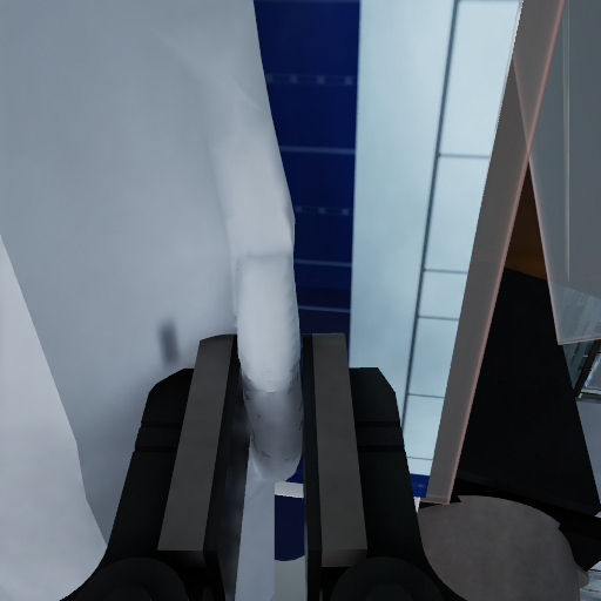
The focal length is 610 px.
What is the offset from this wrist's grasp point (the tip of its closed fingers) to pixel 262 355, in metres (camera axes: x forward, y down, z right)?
(-0.013, -0.009, -0.001)

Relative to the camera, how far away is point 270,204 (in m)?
0.087

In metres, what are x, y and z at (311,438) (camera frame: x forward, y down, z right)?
(0.079, 0.018, 0.001)

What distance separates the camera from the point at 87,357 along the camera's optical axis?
0.260ft

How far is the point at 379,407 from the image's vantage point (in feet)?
0.289

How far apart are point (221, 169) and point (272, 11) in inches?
2.66

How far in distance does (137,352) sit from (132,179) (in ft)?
0.083

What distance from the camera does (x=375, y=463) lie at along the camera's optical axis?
0.265 ft

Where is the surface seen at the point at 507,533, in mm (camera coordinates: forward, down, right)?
(430, 163, 145)

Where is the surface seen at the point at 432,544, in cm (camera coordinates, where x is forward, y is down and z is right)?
(43.9, 17.4, 9.4)

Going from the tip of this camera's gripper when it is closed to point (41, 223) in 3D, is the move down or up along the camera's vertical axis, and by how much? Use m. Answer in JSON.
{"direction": "up", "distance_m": 0.025}

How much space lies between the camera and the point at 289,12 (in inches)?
5.21

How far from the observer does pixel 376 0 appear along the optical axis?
12.8cm

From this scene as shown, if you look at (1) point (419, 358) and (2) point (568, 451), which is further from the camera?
(2) point (568, 451)

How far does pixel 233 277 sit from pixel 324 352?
17mm

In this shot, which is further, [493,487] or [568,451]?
[568,451]

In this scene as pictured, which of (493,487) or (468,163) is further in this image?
(493,487)

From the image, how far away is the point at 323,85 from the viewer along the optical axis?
14.2 centimetres

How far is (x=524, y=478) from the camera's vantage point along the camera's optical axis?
463mm

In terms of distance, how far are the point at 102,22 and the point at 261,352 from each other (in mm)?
44

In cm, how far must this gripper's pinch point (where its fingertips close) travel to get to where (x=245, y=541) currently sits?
6.7

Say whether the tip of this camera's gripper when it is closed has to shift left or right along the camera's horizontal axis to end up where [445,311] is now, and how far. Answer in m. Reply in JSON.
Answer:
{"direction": "right", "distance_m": 0.047}

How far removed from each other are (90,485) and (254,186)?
50 millimetres

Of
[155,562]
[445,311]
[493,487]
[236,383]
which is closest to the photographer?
[155,562]

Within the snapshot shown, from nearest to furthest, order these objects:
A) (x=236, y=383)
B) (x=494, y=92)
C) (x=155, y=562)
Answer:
1. (x=155, y=562)
2. (x=236, y=383)
3. (x=494, y=92)

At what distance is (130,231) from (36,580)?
0.296 feet

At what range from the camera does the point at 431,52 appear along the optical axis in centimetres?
13.3
